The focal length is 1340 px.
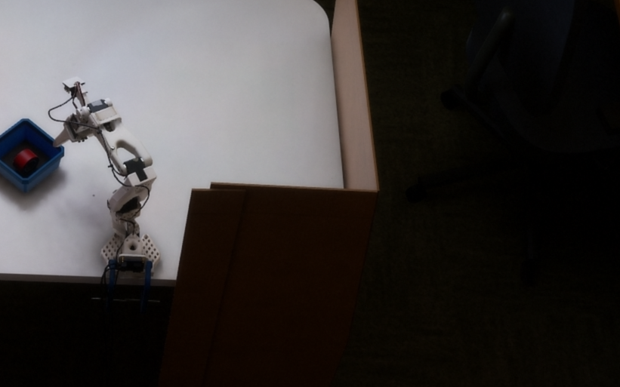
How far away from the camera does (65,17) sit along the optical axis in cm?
283.3

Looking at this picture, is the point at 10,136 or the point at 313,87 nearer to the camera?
the point at 10,136

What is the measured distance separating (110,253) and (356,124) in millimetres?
523

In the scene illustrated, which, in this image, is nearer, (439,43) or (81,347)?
(81,347)

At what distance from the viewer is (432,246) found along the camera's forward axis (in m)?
3.568

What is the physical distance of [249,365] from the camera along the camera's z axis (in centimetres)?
278.9

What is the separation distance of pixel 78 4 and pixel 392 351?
117.6 cm

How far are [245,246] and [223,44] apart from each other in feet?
2.036

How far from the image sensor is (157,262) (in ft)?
8.238

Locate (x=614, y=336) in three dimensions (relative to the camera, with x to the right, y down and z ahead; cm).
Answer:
(79.7, 37.6, 350.1)

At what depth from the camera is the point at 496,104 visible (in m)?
3.269

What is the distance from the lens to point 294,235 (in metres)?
2.391

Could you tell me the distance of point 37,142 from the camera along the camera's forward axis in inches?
102.88

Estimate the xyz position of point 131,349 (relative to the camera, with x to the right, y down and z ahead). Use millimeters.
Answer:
(-434, 379, 3239)

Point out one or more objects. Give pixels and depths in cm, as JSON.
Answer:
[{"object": "cardboard wall", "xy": [356, 120], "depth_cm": 255.2}]

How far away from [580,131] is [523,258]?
1.588ft

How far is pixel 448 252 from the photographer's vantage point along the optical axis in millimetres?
3566

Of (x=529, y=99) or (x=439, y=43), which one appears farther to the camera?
(x=439, y=43)
